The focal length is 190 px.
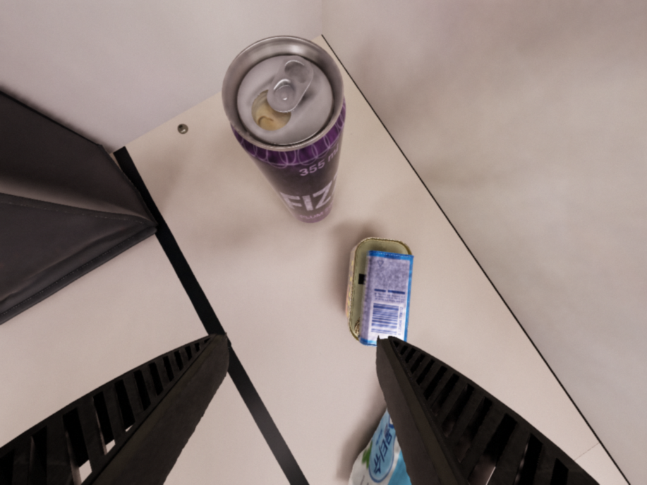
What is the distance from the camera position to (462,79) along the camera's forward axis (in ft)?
0.460

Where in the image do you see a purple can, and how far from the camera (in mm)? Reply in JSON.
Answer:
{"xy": [294, 119], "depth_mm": 83}

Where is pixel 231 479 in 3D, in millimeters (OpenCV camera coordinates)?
(-103, 264, 209)

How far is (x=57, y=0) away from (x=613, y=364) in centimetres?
51.6

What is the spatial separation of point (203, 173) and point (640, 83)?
1.098ft

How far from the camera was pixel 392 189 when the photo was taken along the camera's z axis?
0.237m

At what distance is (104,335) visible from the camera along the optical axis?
0.224 meters

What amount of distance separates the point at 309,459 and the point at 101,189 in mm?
380

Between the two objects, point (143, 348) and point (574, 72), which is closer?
point (574, 72)

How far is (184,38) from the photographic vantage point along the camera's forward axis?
0.190 meters

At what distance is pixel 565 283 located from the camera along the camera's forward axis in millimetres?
153

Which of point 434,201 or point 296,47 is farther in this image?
point 434,201

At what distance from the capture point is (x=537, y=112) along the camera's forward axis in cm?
11.5

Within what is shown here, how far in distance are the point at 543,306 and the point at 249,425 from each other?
33.5 centimetres

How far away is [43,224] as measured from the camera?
0.528ft

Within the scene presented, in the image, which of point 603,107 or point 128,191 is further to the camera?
point 128,191

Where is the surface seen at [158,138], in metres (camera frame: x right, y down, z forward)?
(-0.216, -0.137, 0.246)

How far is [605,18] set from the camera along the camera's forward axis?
0.266ft
